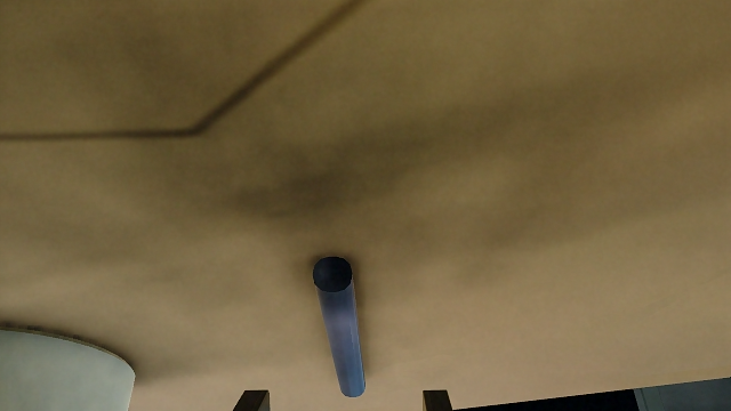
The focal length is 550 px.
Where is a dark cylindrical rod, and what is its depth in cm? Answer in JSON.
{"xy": [332, 290], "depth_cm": 15.6}
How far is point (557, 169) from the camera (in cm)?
12.7
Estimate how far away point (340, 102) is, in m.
0.109
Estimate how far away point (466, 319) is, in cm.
19.7
